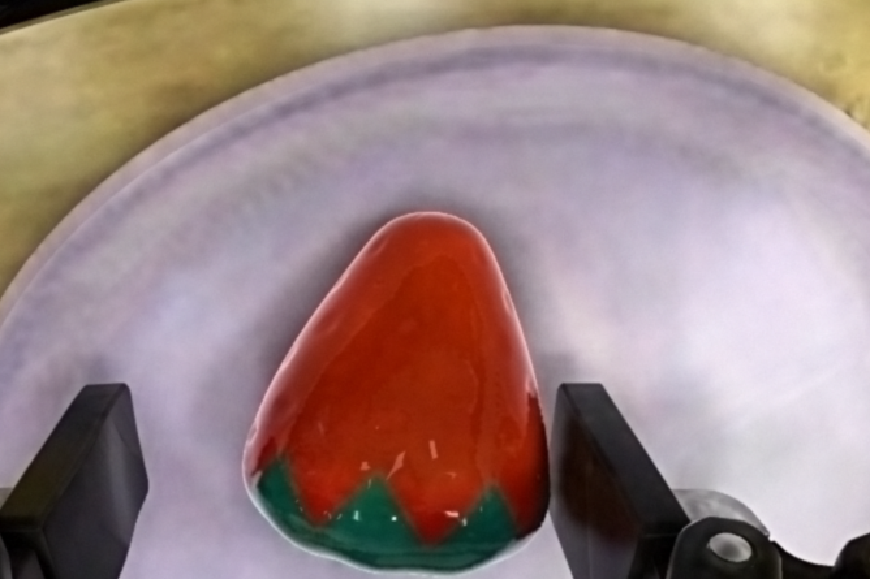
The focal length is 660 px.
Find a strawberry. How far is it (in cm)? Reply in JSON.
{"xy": [422, 336], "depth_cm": 8.4}
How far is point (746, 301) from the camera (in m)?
0.111
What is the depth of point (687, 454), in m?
0.125
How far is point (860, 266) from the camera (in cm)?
10.6
